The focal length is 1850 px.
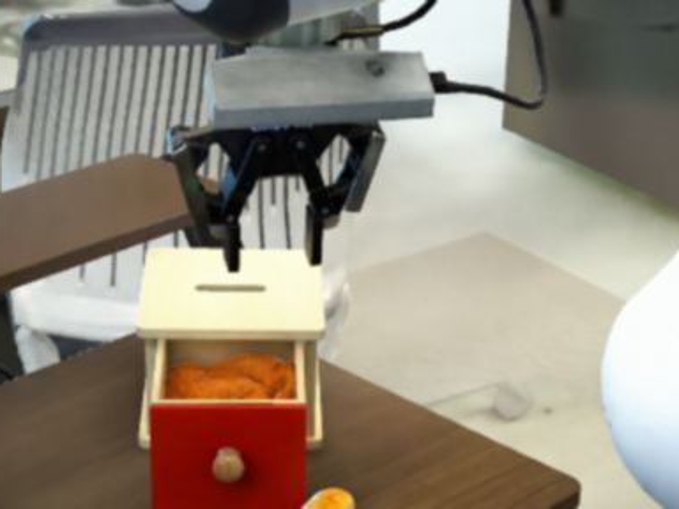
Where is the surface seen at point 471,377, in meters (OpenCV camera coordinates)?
(0.221, 0.206, 3.106)

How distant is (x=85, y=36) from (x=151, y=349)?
64.1cm

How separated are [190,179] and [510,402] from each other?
1914mm

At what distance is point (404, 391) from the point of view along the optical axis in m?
3.05

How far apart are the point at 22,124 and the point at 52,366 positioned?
0.58 m

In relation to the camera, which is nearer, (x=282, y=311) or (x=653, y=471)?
(x=653, y=471)

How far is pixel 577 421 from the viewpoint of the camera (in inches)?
117.42

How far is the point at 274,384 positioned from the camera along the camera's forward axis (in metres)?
1.43

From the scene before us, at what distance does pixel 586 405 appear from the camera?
3032mm

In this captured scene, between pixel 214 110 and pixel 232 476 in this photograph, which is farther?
pixel 232 476

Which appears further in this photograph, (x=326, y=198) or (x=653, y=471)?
(x=326, y=198)

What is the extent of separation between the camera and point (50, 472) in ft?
4.74

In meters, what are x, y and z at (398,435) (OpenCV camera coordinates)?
(0.048, 0.148, 1.513)

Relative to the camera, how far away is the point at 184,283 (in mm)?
1507

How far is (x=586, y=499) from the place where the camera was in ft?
9.09

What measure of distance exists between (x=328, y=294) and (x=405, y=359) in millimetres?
889

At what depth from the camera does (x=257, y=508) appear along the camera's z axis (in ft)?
4.54
